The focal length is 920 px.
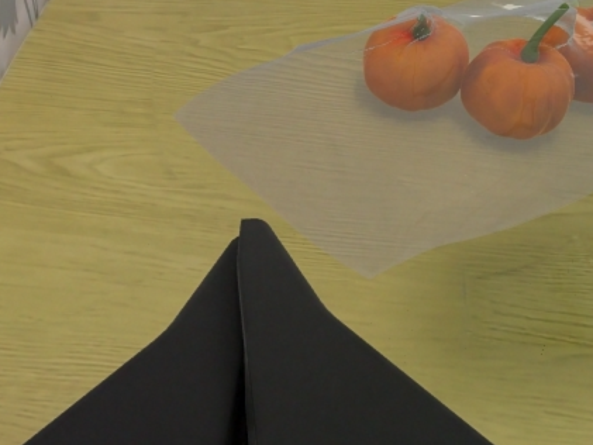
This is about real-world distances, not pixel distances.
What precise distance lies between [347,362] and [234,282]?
0.095 feet

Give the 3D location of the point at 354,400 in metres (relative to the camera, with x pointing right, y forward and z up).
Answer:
(0.004, 0.063, -0.012)

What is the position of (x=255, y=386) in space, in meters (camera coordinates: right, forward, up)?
(-0.003, 0.065, -0.012)

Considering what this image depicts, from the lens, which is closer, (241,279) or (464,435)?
(464,435)

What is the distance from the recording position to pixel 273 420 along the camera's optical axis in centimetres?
6.0

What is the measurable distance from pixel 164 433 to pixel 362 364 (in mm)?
16

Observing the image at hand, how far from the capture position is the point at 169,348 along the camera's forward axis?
3.09 inches

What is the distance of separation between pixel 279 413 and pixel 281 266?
3.3 centimetres

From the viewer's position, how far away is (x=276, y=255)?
0.097 meters

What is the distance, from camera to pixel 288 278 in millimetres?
89

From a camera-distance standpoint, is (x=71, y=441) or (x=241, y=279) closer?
(x=71, y=441)

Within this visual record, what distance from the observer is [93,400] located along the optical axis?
0.225 ft

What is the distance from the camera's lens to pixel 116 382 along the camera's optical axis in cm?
7.2

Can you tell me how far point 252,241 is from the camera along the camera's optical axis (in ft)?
0.335

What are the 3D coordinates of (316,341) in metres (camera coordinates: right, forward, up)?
(0.002, 0.074, -0.010)

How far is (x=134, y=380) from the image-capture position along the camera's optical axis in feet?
0.236

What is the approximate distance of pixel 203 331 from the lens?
8.2 cm

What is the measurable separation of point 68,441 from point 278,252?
40mm
